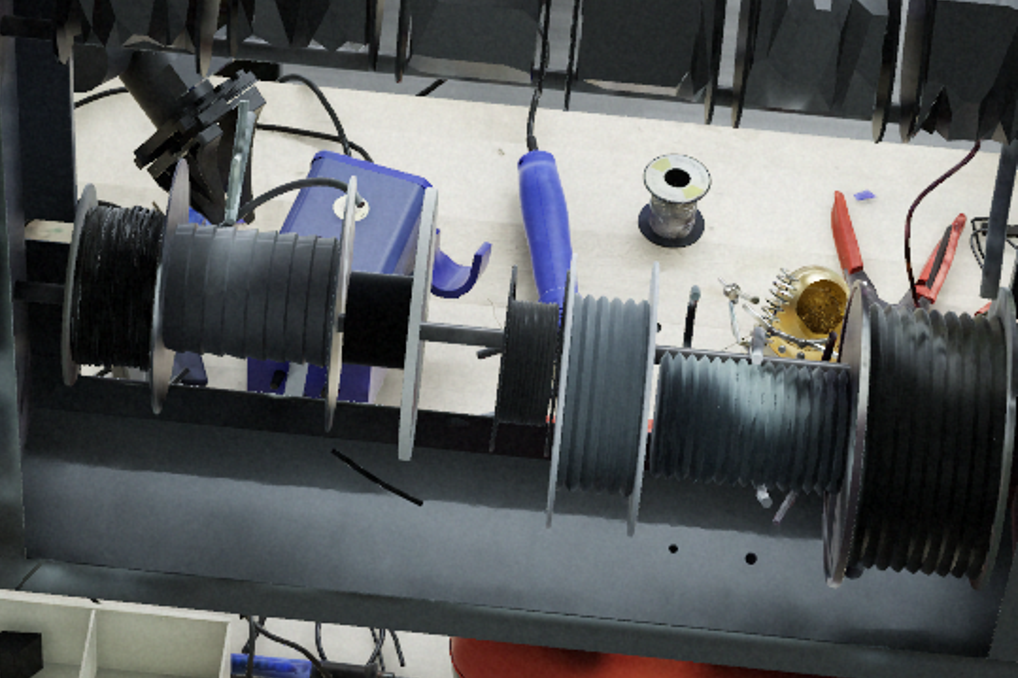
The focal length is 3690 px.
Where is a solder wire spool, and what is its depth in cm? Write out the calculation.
Location: (680, 218)
Edges: (666, 247), (680, 155)
Apparent size = √((680 - 666)² + (247 - 155)²) = 93 px
Actual size ≈ 7.6 cm
Depth = focal length × actual size / apparent size = 3690 × 7.6 / 93 = 301.5 cm
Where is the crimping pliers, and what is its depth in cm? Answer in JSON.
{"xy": [954, 231], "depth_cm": 301.0}
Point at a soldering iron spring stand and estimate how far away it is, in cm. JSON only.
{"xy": [816, 344], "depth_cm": 283.9}
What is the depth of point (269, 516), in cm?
243.9
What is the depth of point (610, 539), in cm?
243.7
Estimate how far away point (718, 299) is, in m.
2.979
